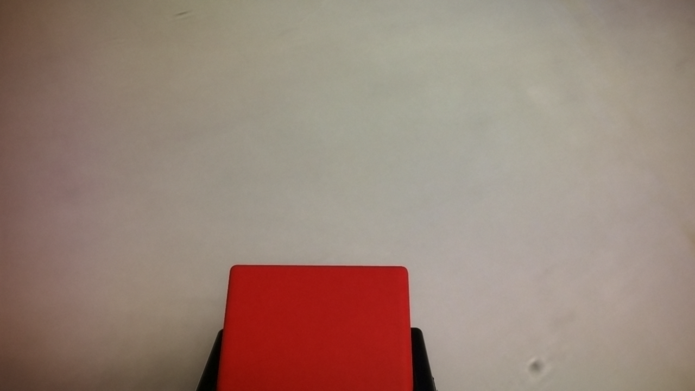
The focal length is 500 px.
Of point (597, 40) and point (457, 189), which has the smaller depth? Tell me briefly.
Between point (597, 40) and point (457, 189), the one closer to the camera is point (457, 189).

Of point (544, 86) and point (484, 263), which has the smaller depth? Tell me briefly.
Between point (544, 86) and point (484, 263), the one closer to the camera is point (484, 263).

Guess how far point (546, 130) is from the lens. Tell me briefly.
The distance between the lens and point (546, 130) is 286 millimeters.

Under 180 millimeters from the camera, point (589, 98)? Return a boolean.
false

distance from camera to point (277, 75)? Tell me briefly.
The camera sees point (277, 75) at a depth of 305 millimeters.

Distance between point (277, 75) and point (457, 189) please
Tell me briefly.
Point (277, 75) and point (457, 189) are 128 millimeters apart.

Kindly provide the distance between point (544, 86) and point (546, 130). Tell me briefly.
The distance of point (544, 86) from point (546, 130) is about 31 millimeters.

